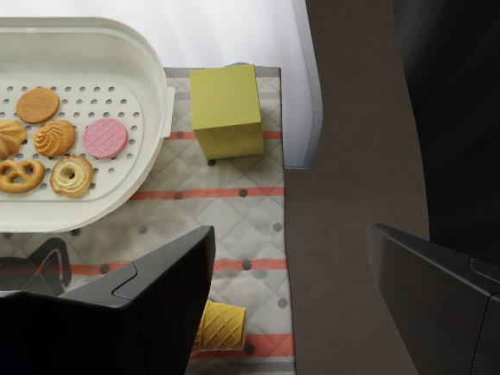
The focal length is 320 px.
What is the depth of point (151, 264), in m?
0.069
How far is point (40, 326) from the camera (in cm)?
3.5
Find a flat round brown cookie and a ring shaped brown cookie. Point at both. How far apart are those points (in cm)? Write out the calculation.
Flat round brown cookie: pixel (39, 108), depth ≈ 33.2 cm
Ring shaped brown cookie: pixel (65, 178), depth ≈ 30.8 cm
Difference in the image plane ≈ 8.6 cm
Depth difference = 33.2 - 30.8 = 2.4 cm
Total distance = sqrt(difference in the image plane^2 + depth difference^2) = sqrt(8.6^2 + 2.4^2) = 8.9 cm
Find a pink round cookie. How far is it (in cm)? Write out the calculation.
Pixel: (103, 147)
Edges: (89, 154), (121, 122)
Apparent size = sqrt((121 - 89)^2 + (154 - 122)^2) = 45 px
True size ≈ 4.4 cm
Depth = focal length * true size / apparent size = 320 * 4.4 / 45 = 31.3 cm
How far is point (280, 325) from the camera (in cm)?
27.4
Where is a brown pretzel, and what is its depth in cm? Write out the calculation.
Pixel: (30, 182)
Edges: (18, 162), (19, 194)
Apparent size = sqrt((19 - 18)^2 + (194 - 162)^2) = 32 px
True size ≈ 3.2 cm
Depth = focal length * true size / apparent size = 320 * 3.2 / 32 = 32.0 cm
